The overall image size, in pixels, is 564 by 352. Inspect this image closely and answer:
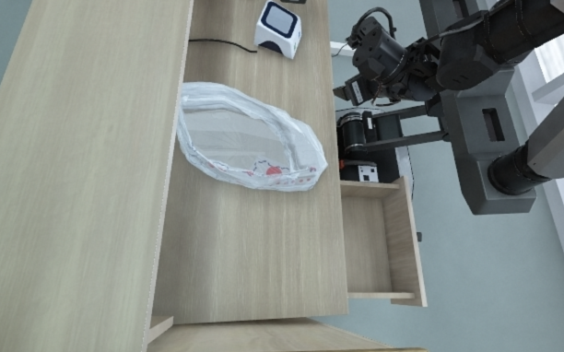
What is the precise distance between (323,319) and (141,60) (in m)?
1.210

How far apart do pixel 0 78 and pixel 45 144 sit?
4.968 ft

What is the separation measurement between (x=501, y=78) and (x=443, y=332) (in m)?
1.140

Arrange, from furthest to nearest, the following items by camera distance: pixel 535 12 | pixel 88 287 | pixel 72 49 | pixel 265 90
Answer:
pixel 265 90 > pixel 72 49 > pixel 535 12 > pixel 88 287

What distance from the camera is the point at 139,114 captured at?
1.172 feet

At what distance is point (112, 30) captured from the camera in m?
0.393

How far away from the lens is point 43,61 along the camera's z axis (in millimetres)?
358

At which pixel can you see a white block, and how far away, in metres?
(277, 26), 0.735 metres

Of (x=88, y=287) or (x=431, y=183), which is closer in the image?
(x=88, y=287)

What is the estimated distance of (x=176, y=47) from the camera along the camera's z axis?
1.322ft

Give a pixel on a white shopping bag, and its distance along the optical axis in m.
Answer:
[228,134], 0.669 m

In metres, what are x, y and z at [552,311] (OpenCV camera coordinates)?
(1.358, 0.686, 1.470)

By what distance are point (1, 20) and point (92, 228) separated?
184.6cm

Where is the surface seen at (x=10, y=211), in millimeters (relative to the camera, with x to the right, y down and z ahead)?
(-276, 36, 292)

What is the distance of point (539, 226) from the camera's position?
5.393ft

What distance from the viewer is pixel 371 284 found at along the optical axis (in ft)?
2.485

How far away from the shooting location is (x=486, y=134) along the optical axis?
717 mm

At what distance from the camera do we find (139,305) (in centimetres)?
28.4

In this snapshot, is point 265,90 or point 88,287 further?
point 265,90
